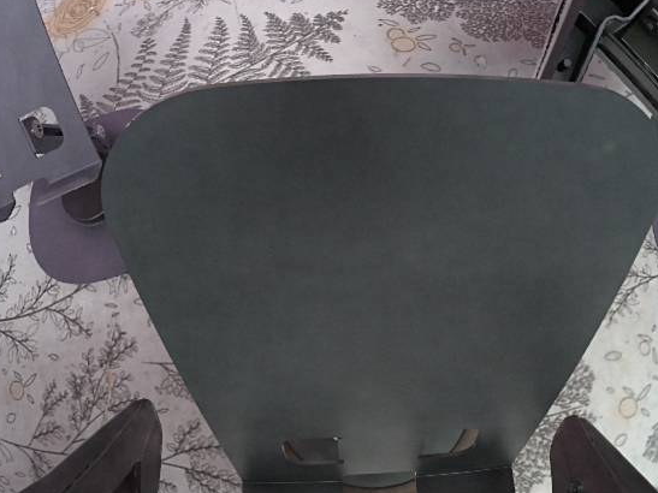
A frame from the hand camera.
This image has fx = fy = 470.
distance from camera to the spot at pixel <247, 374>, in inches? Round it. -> 3
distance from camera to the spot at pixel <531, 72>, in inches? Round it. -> 8
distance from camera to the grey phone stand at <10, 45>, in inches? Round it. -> 4
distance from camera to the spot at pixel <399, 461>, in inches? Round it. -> 4
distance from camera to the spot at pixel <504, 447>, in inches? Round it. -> 4
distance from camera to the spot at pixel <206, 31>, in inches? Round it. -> 9
